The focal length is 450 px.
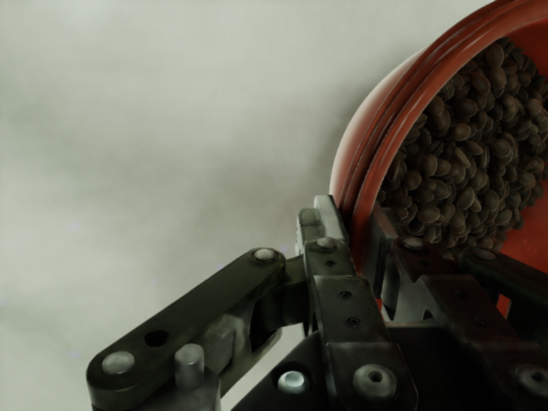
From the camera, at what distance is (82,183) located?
0.633ft

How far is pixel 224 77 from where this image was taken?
0.661ft

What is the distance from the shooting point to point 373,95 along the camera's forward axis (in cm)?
17.6

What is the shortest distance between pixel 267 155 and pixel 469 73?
97 mm

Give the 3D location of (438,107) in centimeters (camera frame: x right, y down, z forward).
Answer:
(6.3, -3.7, 17.1)

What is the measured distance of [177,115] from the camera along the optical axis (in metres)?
0.20

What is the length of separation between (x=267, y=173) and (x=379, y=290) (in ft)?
0.34

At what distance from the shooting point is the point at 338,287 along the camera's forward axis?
3.92 inches

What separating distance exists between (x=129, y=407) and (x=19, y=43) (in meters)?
0.15

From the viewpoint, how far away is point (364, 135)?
0.486ft

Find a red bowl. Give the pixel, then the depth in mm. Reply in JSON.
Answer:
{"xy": [519, 23], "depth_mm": 140}

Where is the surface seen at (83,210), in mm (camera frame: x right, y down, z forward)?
(-84, 2, 197)

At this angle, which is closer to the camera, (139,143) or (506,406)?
(506,406)

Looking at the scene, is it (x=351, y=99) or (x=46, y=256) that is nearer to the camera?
(x=46, y=256)

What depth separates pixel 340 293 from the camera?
98mm

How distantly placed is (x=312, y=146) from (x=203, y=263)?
0.08 metres

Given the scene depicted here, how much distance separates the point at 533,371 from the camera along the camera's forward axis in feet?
0.24

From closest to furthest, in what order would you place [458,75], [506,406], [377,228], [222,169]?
1. [506,406]
2. [377,228]
3. [458,75]
4. [222,169]
